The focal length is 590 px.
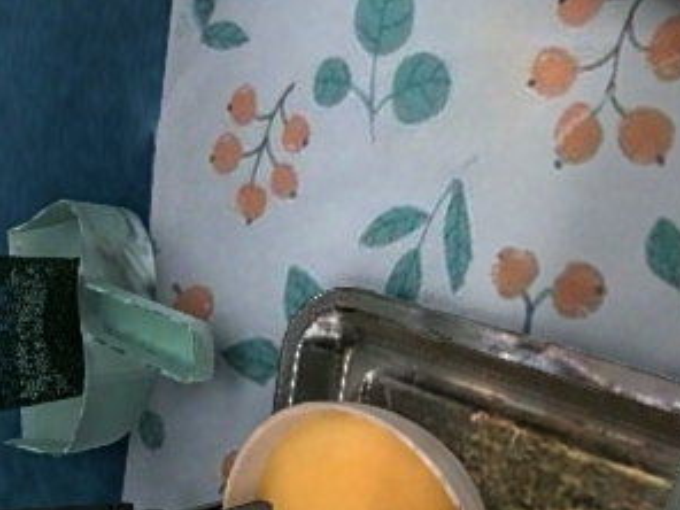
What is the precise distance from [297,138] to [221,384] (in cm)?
13.9

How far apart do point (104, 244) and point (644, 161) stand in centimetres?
27.4

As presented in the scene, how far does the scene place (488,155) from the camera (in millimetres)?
256

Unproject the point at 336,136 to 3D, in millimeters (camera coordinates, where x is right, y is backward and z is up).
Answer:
(2, -302, 54)

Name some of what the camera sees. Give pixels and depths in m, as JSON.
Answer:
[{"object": "green dustpan", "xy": [109, 403], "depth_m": 0.350}]

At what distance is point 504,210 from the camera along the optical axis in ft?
0.819

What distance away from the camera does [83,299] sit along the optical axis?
1.105ft

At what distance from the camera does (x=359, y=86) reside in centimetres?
29.6

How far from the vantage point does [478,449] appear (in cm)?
24.8

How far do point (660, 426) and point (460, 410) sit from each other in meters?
0.088

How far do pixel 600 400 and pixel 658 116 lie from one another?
0.369ft

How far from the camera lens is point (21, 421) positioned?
0.441 m

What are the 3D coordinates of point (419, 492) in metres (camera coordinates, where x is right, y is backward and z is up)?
(0.029, -0.204, -0.087)

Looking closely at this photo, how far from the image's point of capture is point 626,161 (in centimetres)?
22.1

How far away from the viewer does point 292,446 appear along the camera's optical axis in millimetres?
242
